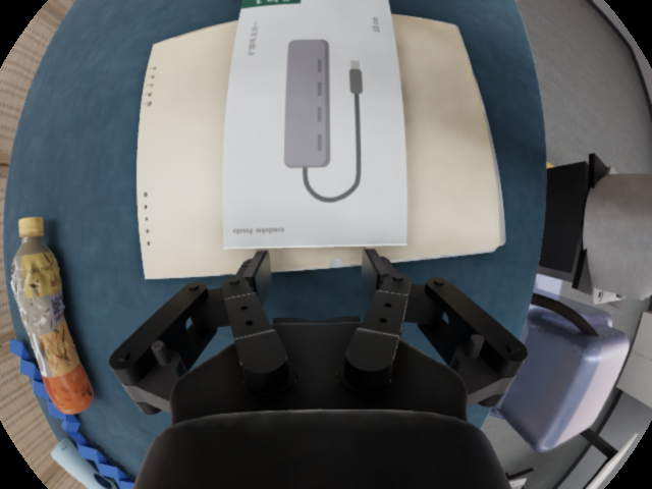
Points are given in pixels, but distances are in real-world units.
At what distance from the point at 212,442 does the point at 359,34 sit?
20.1cm

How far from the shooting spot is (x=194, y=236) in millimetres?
166

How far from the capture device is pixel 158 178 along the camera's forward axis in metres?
0.160

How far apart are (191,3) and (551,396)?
0.675 m

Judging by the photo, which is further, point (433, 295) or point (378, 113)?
point (378, 113)

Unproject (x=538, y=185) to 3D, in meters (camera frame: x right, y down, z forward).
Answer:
(0.203, -0.056, 0.180)

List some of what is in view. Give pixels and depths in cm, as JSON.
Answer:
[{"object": "plastic drink bottle", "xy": [67, 366], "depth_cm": 14.2}]

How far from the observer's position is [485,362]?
0.222ft

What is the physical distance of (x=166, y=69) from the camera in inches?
5.97

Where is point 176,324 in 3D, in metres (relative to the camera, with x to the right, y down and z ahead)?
(-0.055, 0.030, 0.080)

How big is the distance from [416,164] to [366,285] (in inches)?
3.68

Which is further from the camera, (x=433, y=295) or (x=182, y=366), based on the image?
(x=433, y=295)

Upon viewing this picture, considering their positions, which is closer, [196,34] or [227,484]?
[227,484]

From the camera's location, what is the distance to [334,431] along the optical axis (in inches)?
0.92

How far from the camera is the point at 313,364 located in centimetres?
6.6

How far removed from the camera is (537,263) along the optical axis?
7.35 inches

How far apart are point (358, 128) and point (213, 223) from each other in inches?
4.49

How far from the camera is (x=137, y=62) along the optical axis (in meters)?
0.154
